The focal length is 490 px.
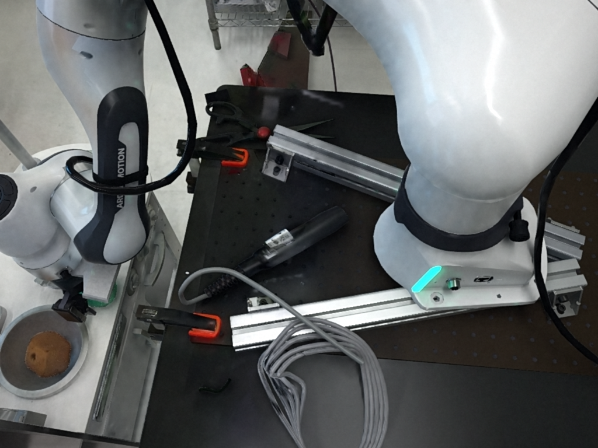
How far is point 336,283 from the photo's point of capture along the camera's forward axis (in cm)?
67.3

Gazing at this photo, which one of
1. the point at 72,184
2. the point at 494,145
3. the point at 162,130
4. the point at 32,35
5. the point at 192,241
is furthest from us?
the point at 32,35

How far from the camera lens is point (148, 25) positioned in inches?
73.66

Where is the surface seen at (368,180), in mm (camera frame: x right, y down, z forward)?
(99, -62, 698)

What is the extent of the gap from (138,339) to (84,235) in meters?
0.518

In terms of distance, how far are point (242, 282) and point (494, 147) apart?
44.9cm

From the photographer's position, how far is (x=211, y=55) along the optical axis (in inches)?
71.13

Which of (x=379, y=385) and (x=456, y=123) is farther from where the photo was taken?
(x=379, y=385)

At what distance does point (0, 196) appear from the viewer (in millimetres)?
602

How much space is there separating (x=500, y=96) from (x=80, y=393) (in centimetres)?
84.8

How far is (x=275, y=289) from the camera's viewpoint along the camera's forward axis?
669 mm

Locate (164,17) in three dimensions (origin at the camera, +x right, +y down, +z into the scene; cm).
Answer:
(-51.7, -79.4, 189.0)

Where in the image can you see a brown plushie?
(46, 346)

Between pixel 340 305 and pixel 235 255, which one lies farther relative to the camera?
pixel 235 255

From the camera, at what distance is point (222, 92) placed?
2.736ft

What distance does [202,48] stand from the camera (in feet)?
5.973

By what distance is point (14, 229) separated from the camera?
0.612 meters

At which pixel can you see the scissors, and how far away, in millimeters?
(261, 134), 777 millimeters

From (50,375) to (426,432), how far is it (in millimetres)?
665
